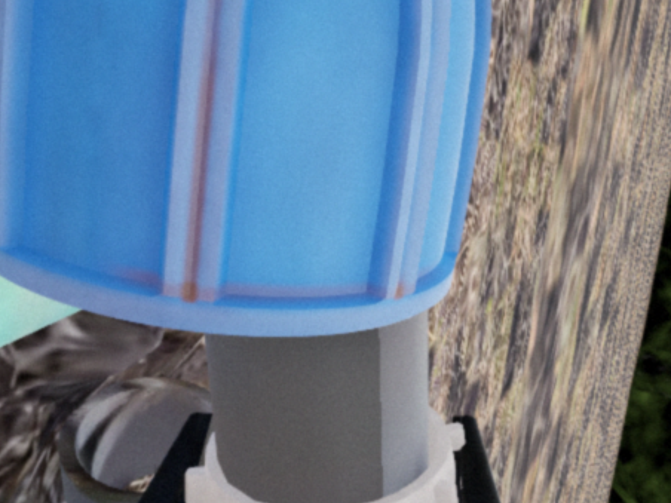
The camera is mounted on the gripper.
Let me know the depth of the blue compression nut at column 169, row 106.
8.1 cm
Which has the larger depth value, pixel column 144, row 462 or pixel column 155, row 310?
pixel column 144, row 462
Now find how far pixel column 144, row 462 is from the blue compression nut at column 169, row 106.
27.9 cm
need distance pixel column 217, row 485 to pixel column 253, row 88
5.1 cm
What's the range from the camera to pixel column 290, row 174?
8.3 cm
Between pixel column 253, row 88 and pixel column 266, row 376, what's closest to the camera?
pixel column 253, row 88
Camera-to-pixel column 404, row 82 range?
8.5 cm
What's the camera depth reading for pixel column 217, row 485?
11.0 cm
